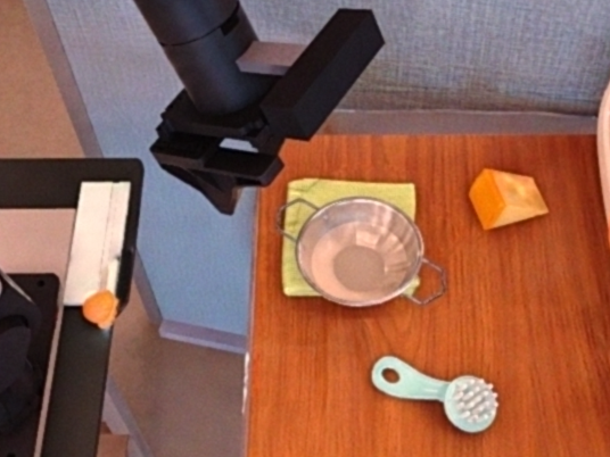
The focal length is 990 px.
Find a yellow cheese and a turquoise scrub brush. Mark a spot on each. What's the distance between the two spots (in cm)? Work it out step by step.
Yellow cheese: at (496, 190), depth ~ 80.3 cm
Turquoise scrub brush: at (466, 408), depth ~ 72.1 cm
Gap in the image plane ~ 16.8 cm
Depth gap = 80.3 - 72.1 = 8.2 cm
Total distance = sqrt(gap in the image plane**2 + depth gap**2) = sqrt(16.8**2 + 8.2**2) = 18.7 cm
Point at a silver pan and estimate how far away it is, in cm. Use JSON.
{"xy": [364, 258], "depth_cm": 79.7}
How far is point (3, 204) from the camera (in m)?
0.839
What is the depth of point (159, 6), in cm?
57.8
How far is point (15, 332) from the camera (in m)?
0.626
